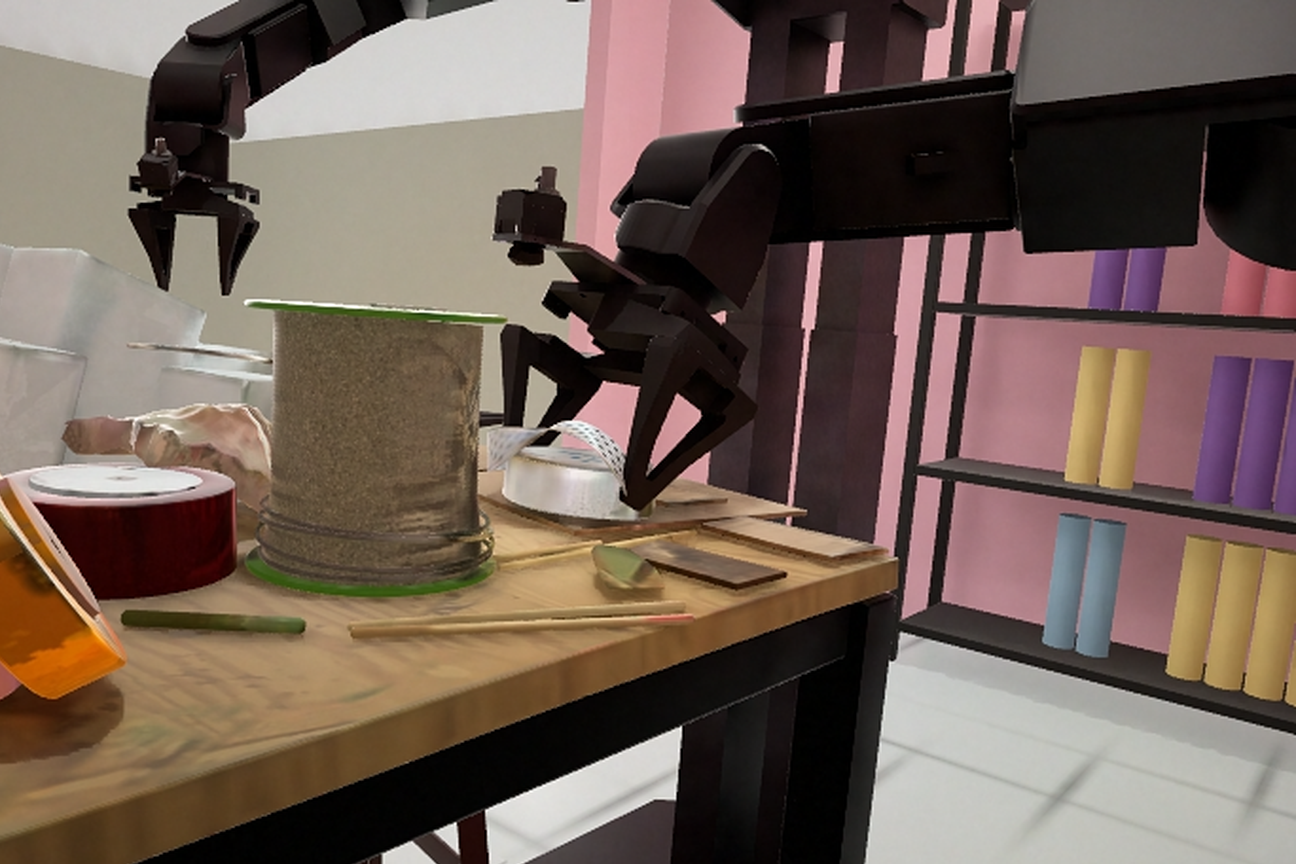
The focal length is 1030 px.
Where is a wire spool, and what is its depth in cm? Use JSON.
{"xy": [412, 516], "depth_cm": 37.3}
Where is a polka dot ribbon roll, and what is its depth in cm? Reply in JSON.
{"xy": [576, 482], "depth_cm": 49.1}
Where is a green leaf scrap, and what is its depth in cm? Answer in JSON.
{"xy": [616, 575], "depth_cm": 39.5}
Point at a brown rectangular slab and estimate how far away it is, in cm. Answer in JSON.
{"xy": [728, 575], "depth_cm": 41.4}
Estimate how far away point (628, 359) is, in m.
0.561
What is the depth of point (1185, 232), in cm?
48.2
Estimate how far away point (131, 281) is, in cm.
48.2
